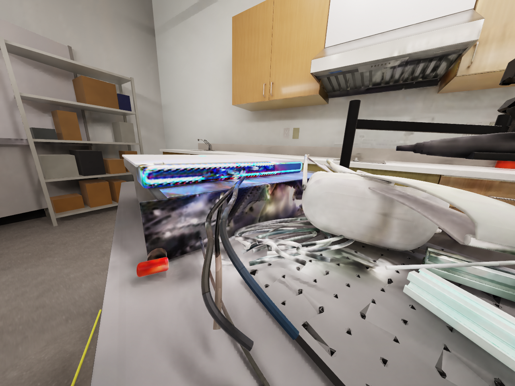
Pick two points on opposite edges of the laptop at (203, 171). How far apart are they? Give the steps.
Actual size ≈ 38.6 cm
Opposite edges: (129, 171), (300, 171)
Size in the image = 300 - 129 = 171 px
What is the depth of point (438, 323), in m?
0.153
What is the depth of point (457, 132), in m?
0.496
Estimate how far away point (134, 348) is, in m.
0.134
